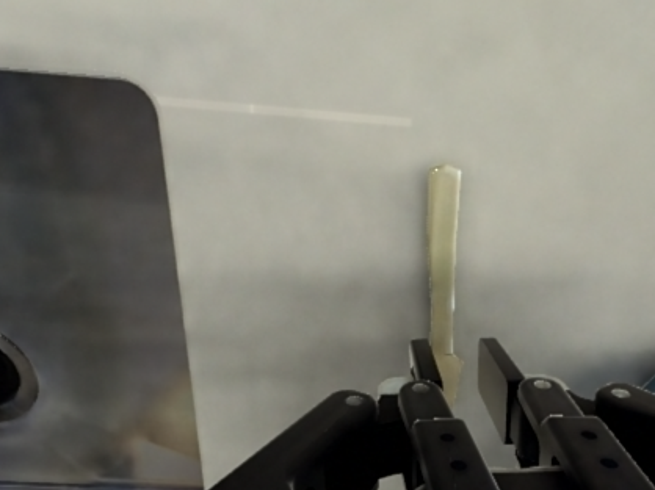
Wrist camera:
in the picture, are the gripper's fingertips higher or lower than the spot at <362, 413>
In the picture, the gripper's fingertips appear higher than the spot at <362, 413>.

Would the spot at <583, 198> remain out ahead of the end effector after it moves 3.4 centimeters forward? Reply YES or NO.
NO

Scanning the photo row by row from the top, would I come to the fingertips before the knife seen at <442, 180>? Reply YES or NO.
NO.

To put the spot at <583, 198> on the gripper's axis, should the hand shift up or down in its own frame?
To aim directly at the spot at <583, 198>, the end effector must shift, in its own frame, up.

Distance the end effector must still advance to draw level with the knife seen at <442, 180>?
The knife seen at <442, 180> is 0.009 meters ahead.

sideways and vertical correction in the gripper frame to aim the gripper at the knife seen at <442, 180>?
Move 0.004 meters to the left and 0.067 meters up.

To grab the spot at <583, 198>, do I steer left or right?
Right!

